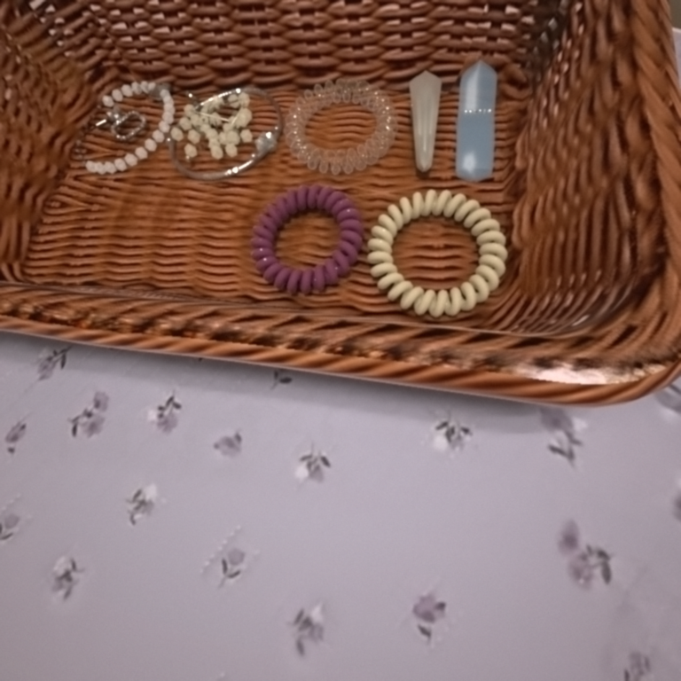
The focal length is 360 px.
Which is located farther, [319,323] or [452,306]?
[452,306]

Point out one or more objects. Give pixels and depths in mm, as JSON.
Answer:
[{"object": "cream coil hair tie", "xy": [443, 299], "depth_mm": 135}, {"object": "white bead bracelet", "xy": [164, 90], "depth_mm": 201}, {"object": "thin silver bracelet", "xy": [265, 138], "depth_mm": 179}, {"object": "light blue hair clip", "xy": [471, 111], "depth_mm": 159}, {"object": "clear coil hair tie", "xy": [305, 146], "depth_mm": 168}, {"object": "pearly hair clip", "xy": [426, 113], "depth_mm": 161}]

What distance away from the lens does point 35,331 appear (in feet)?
0.348

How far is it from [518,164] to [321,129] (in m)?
0.096

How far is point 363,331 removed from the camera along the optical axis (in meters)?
0.086

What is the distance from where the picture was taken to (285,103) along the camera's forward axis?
0.635ft

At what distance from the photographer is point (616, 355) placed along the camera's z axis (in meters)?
0.076

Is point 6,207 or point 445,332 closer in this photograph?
point 445,332

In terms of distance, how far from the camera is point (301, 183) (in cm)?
17.4

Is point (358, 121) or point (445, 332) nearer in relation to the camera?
point (445, 332)

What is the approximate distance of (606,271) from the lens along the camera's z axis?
0.330ft

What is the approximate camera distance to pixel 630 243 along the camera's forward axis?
9.4 cm

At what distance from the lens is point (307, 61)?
18.5 centimetres

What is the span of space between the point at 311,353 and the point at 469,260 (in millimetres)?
93

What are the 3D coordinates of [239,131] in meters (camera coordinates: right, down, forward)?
(-0.053, -0.110, 0.191)

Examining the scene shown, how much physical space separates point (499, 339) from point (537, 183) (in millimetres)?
89

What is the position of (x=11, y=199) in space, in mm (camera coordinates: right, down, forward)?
(-164, -70, 181)

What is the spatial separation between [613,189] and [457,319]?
0.061 meters
